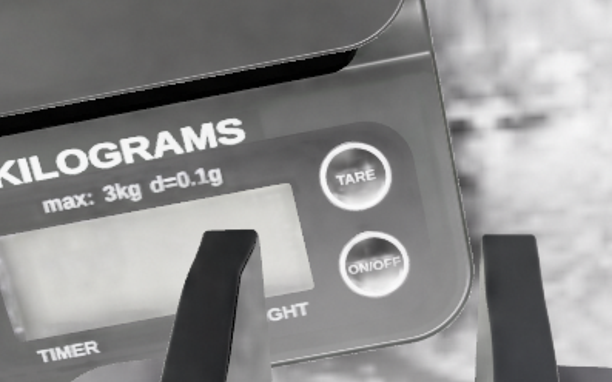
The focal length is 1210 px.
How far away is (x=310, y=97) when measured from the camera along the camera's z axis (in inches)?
9.38

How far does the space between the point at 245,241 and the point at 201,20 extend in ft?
0.25

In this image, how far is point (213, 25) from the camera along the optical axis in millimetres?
221

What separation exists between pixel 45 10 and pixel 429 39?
7.1cm

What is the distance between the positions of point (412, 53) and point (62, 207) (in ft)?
0.25

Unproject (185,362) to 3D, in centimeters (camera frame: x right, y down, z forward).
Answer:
(-1.3, 1.9, 13.4)

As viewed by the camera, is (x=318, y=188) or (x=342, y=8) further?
(x=318, y=188)

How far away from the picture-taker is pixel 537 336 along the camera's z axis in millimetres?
138

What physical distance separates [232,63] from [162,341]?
6.7 centimetres

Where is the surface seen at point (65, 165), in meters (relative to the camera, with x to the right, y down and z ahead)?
(-0.048, -0.005, 0.246)

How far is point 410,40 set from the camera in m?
0.23

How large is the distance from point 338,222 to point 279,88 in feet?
0.10

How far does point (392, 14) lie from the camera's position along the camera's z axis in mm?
218

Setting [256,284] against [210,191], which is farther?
[210,191]

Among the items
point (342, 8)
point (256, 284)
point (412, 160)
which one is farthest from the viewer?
point (412, 160)

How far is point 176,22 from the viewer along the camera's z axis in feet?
0.72

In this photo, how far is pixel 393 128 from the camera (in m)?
0.24

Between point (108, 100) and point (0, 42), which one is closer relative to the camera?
point (0, 42)

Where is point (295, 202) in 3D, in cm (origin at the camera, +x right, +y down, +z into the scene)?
(-0.2, 0.2, 24.5)

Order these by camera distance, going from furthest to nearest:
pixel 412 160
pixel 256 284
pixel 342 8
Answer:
pixel 412 160, pixel 342 8, pixel 256 284

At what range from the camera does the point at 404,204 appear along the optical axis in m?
0.24

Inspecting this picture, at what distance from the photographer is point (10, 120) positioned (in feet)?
0.81

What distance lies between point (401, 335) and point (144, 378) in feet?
0.40
